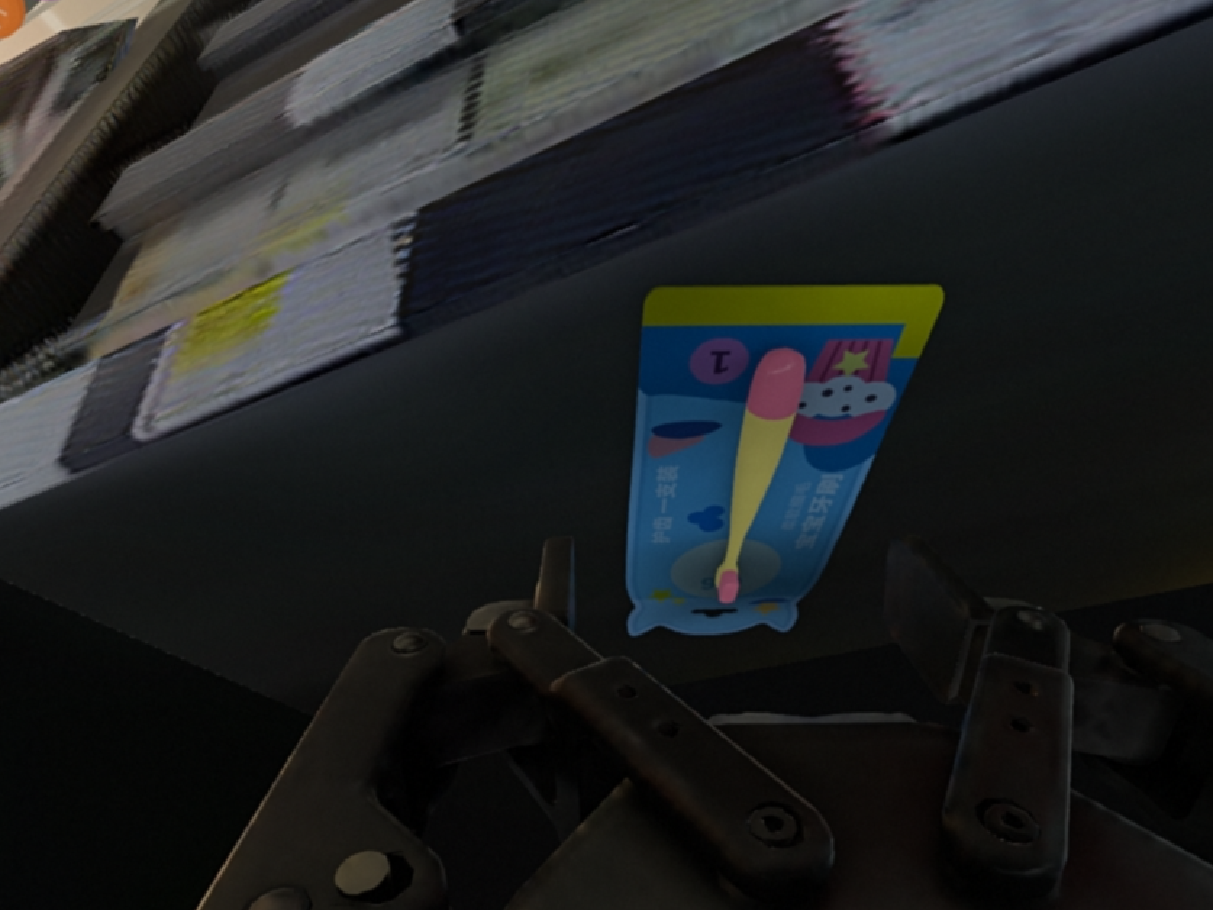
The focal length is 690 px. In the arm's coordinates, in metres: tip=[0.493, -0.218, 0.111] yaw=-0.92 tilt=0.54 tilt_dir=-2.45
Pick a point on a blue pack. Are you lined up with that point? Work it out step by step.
Blue pack: pixel (718, 428)
Going straight down, the gripper lands at: (699, 373)
Gap right in the image ≈ 0.010 m
Gap up in the image ≈ -0.024 m
Image right, in the arm's axes = (cos(yaw), sin(yaw)) = (cos(-0.92), sin(-0.92)) = (0.606, -0.796)
Image up, in the arm's axes = (-sin(yaw), cos(yaw)) = (0.796, 0.606)
Move = gap right × image right + gap up × image up = 0.010 × (0.606, -0.796) + (-0.024) × (0.796, 0.606) = (-0.013, -0.023) m
New position = tip + move = (0.493, -0.218) + (-0.013, -0.023) = (0.480, -0.241) m
Length of the move = √((-0.013)² + (-0.023)²) = 0.026 m
Lined up (within 0.02 m)? 0.026 ≥ 0.02, so no
